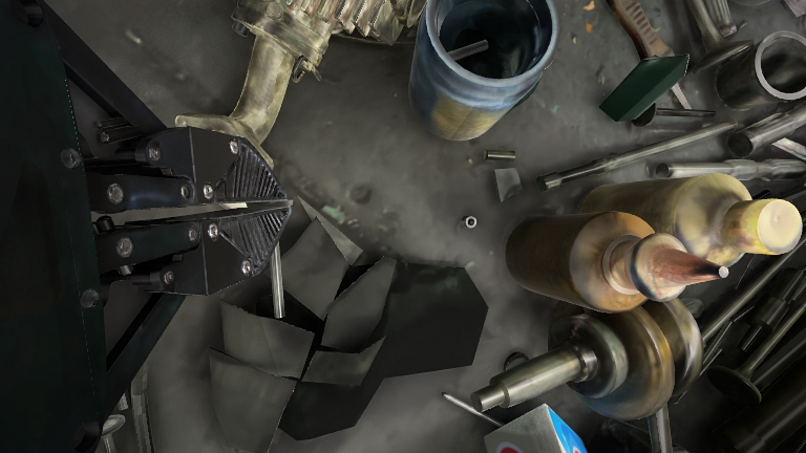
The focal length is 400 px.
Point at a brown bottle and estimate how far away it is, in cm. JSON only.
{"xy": [542, 246], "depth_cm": 24.3}
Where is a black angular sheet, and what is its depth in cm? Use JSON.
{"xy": [406, 303], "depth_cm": 27.7}
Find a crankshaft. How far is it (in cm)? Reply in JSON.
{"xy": [639, 376], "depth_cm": 24.3}
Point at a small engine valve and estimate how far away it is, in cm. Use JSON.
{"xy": [278, 303], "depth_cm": 20.3}
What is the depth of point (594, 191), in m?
0.30
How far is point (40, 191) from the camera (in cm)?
6.1
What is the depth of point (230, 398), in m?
0.25
